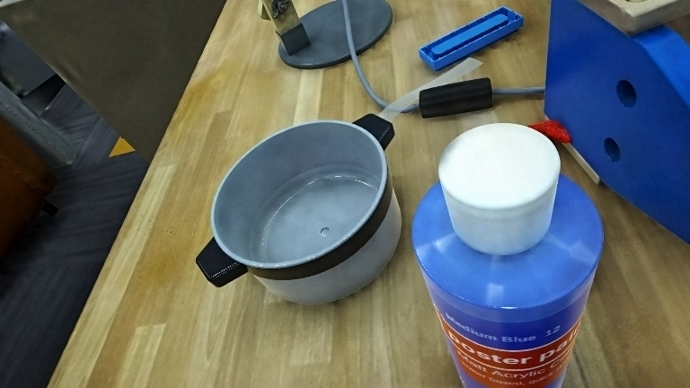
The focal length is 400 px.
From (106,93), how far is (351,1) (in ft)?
3.125

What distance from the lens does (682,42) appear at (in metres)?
0.174

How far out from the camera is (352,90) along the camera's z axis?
16.46 inches

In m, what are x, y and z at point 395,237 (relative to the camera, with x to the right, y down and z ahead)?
(0.035, 0.030, 0.275)

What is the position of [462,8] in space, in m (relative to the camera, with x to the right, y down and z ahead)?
(0.131, -0.207, 0.450)

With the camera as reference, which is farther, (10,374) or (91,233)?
(91,233)

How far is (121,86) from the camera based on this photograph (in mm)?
1138

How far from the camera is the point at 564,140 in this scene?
10.82 inches

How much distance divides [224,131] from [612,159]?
0.361 meters

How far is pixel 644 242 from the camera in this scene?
0.764 feet

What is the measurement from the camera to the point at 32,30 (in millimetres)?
1033

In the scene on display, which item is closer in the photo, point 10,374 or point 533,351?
point 533,351

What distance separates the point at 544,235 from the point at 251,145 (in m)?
0.348

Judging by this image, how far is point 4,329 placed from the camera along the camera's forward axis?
1.490 m

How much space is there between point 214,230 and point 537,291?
0.690 feet

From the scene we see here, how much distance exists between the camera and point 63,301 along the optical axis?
4.870 ft

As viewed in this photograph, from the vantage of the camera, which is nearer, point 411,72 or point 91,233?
point 411,72
